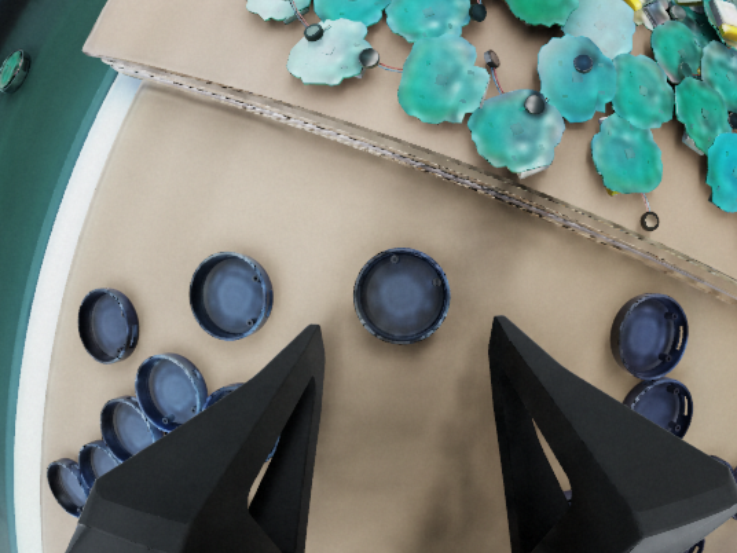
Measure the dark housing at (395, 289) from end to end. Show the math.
Physical size ≈ 3.0 cm
Endpoints: (367, 261), (435, 330)
Apparent size = √((435 - 367)² + (330 - 261)²) = 97 px
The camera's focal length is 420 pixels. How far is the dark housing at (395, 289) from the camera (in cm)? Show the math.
Distance from the camera = focal length × physical size / apparent size = 420 × 3.0 / 97 = 13.0 cm
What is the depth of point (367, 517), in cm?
12.6
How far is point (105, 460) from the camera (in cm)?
13.0
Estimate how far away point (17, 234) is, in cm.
16.0
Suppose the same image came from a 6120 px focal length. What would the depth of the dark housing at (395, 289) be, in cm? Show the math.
Distance from the camera = focal length × physical size / apparent size = 6120 × 3.0 / 97 = 189.3 cm
